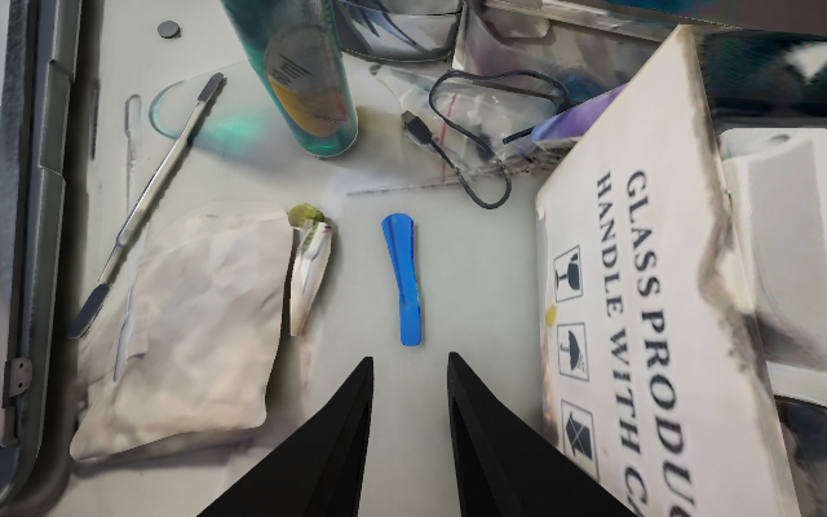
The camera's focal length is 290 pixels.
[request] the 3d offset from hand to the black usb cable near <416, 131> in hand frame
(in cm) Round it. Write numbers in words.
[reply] Zero centimetres to the right, eight centimetres up, eleven centimetres forward.
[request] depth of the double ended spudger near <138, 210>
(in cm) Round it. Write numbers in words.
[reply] Sixteen centimetres.
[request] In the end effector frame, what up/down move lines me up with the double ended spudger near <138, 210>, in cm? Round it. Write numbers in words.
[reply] Four centimetres up.
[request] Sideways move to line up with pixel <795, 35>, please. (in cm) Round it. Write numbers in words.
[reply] Ten centimetres to the right.
